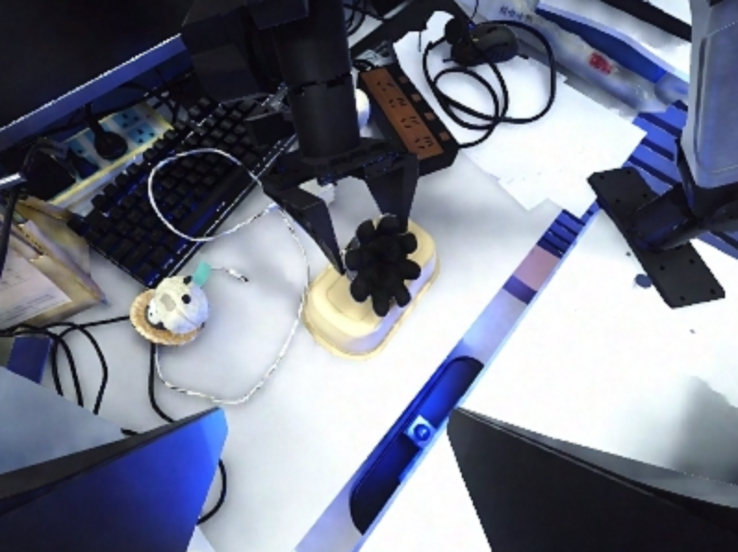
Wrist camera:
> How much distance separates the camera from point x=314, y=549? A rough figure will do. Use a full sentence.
The camera sees point x=314, y=549 at a depth of 87 centimetres.
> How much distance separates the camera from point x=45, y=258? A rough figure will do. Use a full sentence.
The camera sees point x=45, y=258 at a depth of 29 centimetres.
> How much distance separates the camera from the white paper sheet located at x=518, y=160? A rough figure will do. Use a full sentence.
The camera sees the white paper sheet located at x=518, y=160 at a depth of 50 centimetres.
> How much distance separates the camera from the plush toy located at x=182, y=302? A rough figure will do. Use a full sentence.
The camera sees the plush toy located at x=182, y=302 at a depth of 30 centimetres.
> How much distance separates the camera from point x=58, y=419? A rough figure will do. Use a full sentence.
The camera sees point x=58, y=419 at a depth of 25 centimetres.
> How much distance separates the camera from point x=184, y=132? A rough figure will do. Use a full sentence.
The camera sees point x=184, y=132 at a depth of 41 centimetres.
